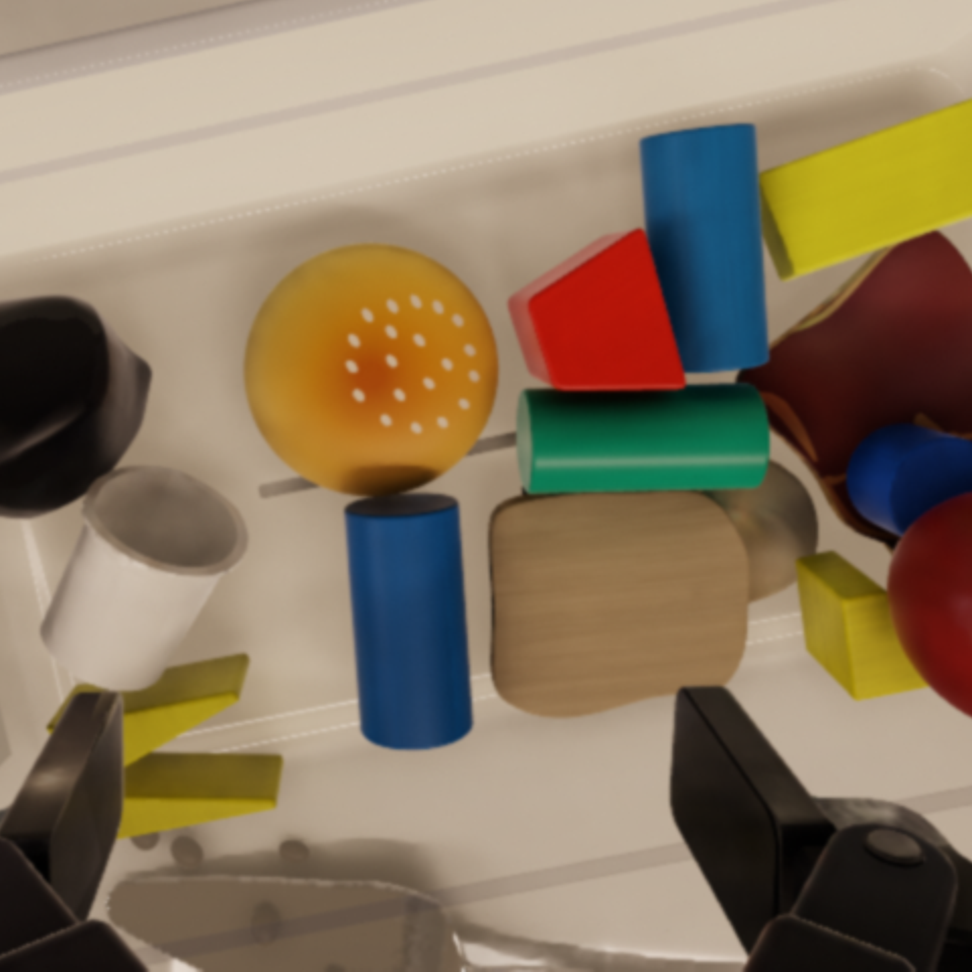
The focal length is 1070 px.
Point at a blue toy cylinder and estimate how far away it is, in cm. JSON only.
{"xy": [434, 683], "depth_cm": 27.5}
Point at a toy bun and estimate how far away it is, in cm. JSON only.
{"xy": [410, 389], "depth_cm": 28.0}
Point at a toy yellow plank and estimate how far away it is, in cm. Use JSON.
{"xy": [926, 193], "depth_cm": 27.4}
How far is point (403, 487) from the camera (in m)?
0.289
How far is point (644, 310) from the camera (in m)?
0.260
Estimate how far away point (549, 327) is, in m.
0.260
